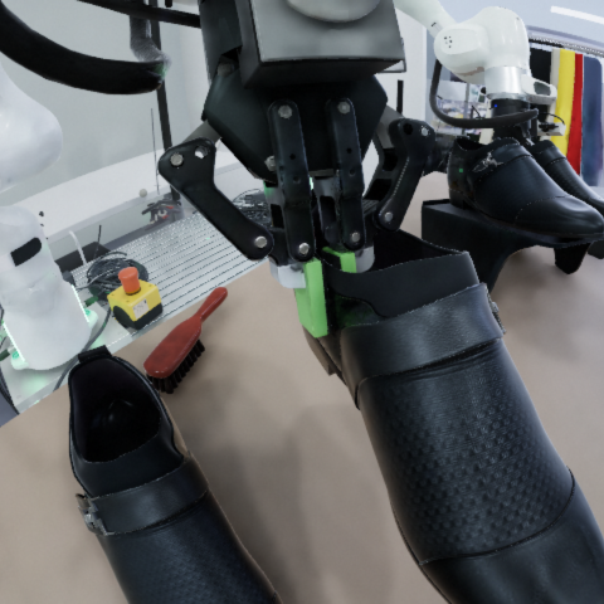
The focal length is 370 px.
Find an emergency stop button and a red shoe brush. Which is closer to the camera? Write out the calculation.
Emergency stop button: at (126, 305), depth ≈ 59.8 cm
Red shoe brush: at (162, 369), depth ≈ 32.0 cm
Comparison: 32.0 < 59.8
Answer: red shoe brush
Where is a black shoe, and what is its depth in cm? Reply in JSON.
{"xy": [476, 181], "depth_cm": 40.4}
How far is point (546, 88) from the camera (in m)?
0.427
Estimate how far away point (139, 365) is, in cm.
36.6
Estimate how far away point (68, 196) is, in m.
1.092
